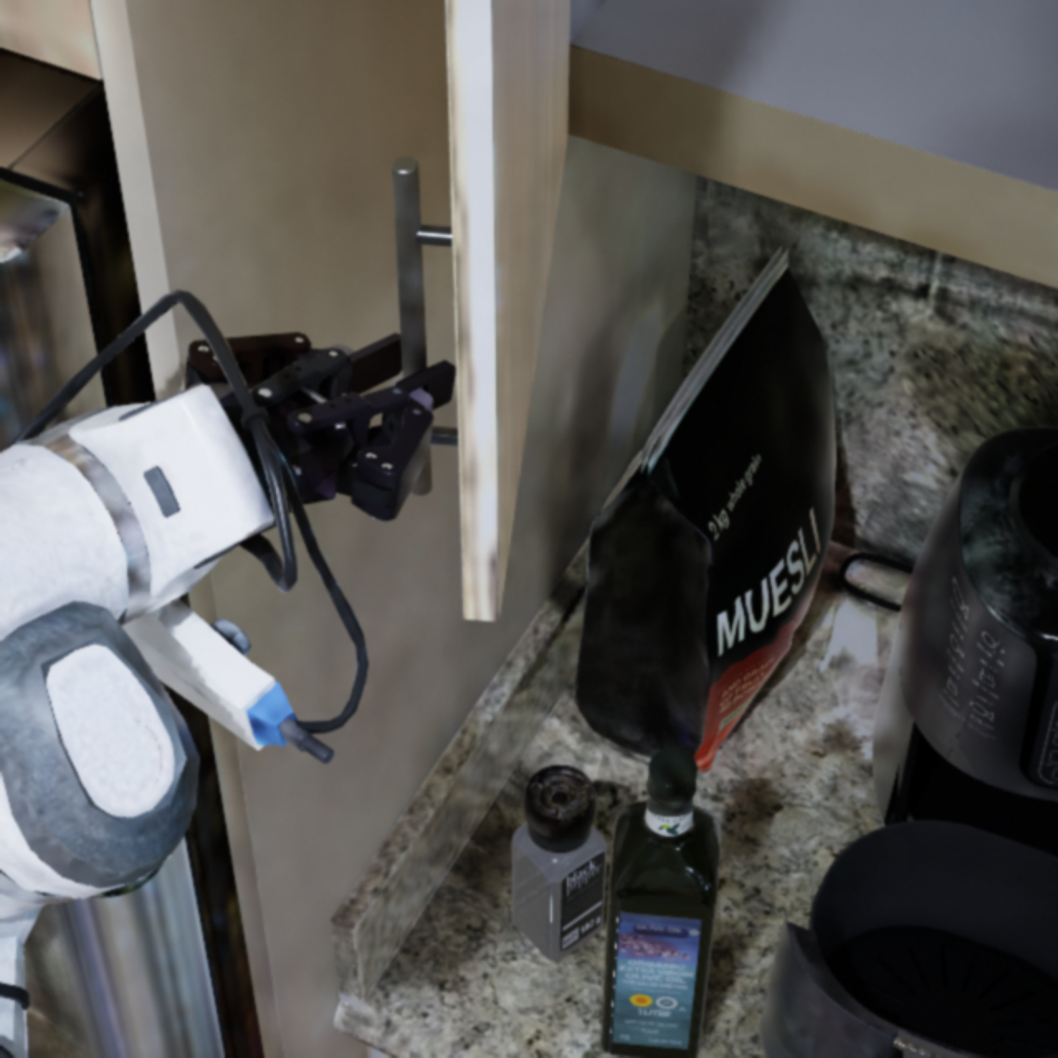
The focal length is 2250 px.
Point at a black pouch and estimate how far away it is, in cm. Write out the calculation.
Location: (658, 609)
Edge pixels: (595, 732), (829, 372)
Size in pixels = √((829 - 595)² + (732 - 372)²) = 429 px
Actual size ≈ 34.7 cm
Distance = focal length × actual size / size in pixels = 2250 × 34.7 / 429 = 182.0 cm
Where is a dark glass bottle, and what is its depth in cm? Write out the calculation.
Location: (662, 862)
Edge pixels: (606, 915), (713, 925)
Size in pixels = √((713 - 606)² + (925 - 915)²) = 107 px
Actual size ≈ 7.2 cm
Distance = focal length × actual size / size in pixels = 2250 × 7.2 / 107 = 151.4 cm
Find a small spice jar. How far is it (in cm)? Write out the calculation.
Location: (561, 896)
Edge pixels: (512, 862), (606, 862)
Size in pixels = 606 - 512 = 94 px
Actual size ≈ 6.9 cm
Distance = focal length × actual size / size in pixels = 2250 × 6.9 / 94 = 165.2 cm
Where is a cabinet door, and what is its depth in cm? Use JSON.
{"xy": [523, 166], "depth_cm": 108.9}
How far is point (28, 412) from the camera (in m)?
1.06
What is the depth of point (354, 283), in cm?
126.6
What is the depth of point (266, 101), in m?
1.10
